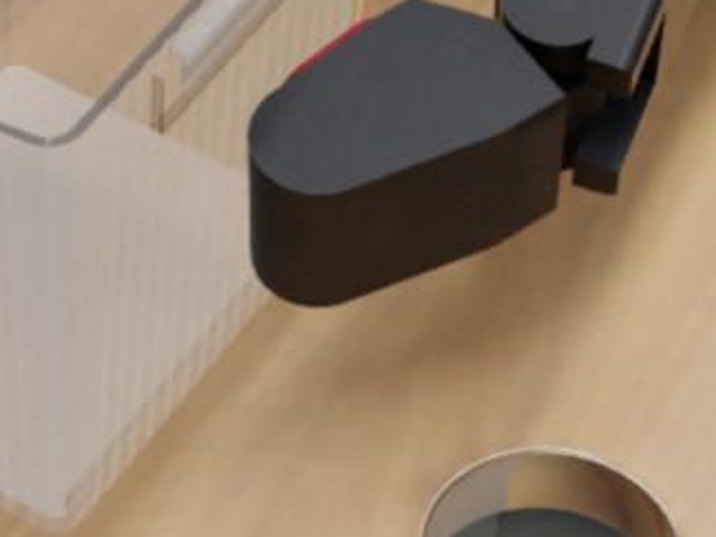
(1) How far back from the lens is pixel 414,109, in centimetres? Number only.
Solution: 65.6
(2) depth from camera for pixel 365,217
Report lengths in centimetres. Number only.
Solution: 65.7
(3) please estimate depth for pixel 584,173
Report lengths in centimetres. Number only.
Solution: 69.1
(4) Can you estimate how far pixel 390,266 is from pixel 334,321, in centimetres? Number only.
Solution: 6.5
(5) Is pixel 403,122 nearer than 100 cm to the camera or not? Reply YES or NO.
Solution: YES
